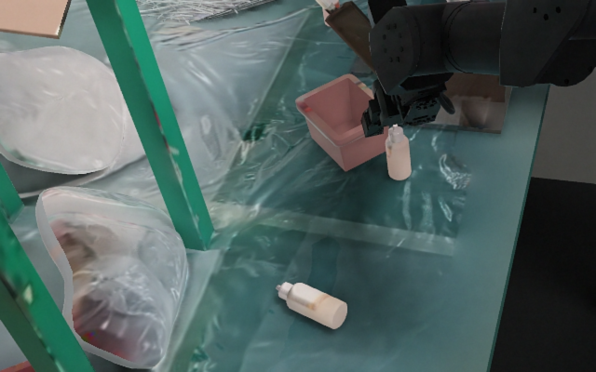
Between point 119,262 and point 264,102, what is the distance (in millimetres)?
471

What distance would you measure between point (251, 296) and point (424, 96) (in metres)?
0.386

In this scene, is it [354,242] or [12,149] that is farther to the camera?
[12,149]

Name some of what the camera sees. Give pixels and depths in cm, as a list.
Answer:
- squeeze bottle [393,140]: 131.8 cm
- clear plastic bag [116,272]: 120.0 cm

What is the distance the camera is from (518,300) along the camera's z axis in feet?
5.517

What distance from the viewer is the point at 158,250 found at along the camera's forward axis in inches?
49.28

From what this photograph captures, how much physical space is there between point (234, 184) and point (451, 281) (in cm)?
39.9

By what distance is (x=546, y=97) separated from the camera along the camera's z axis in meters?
1.469

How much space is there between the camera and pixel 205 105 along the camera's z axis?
158.1 cm

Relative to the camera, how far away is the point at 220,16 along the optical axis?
178.0 cm

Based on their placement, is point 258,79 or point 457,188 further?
point 258,79

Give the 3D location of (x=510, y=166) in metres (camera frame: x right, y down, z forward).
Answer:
(0.326, -0.029, 1.351)

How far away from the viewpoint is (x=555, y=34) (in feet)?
2.359

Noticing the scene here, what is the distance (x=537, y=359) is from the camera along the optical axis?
5.193 feet

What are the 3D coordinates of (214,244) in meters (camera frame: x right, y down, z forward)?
(-0.126, 0.088, 1.330)

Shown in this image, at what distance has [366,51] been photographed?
1.479 meters

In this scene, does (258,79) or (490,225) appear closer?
(490,225)

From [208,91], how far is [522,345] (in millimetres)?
738
